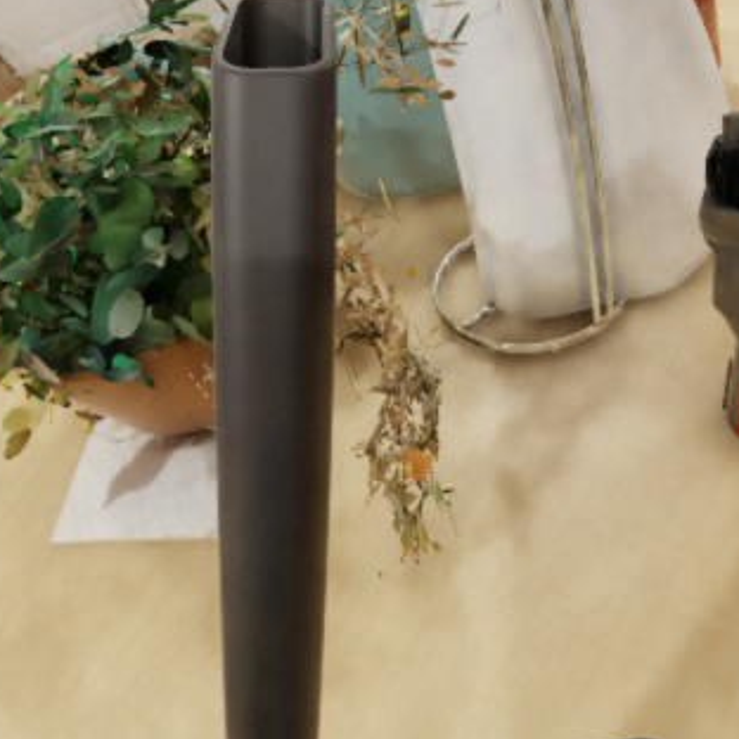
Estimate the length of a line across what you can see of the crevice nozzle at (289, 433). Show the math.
Physical size ≈ 1.5 cm
Edges: (215, 433), (331, 433)
Size in pixels = 331 - 215 = 116 px
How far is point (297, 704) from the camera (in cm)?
10.6
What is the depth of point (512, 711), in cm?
27.0
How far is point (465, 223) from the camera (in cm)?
47.6
